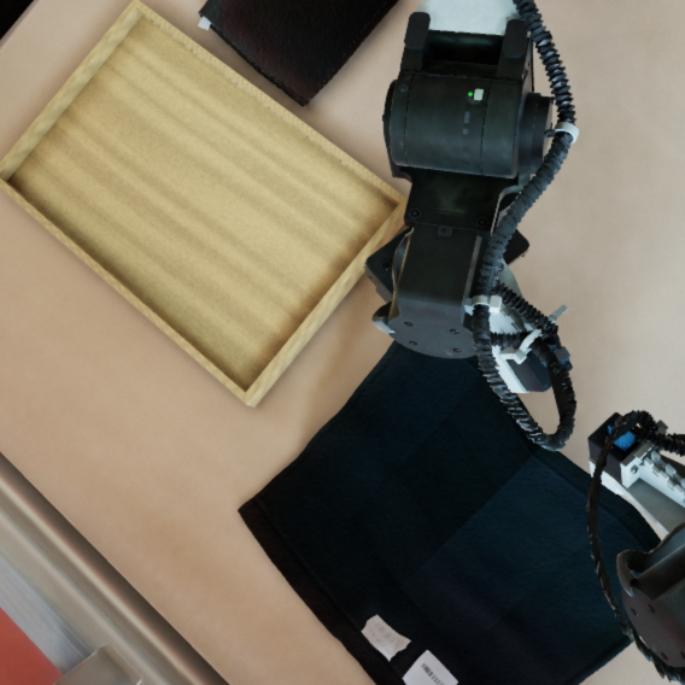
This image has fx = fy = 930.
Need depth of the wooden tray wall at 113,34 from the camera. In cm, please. Looks like 99.4 cm.
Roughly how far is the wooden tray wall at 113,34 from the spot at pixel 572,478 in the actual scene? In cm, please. That's roughly 67.2 cm.
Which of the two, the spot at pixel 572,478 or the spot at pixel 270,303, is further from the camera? The farther one is the spot at pixel 270,303.
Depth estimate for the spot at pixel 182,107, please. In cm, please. Maybe 97.7 cm.
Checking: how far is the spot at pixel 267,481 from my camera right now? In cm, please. Close to 89.4 cm.
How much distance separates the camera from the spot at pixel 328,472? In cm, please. 86.6 cm.
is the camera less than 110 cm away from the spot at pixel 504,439 Yes
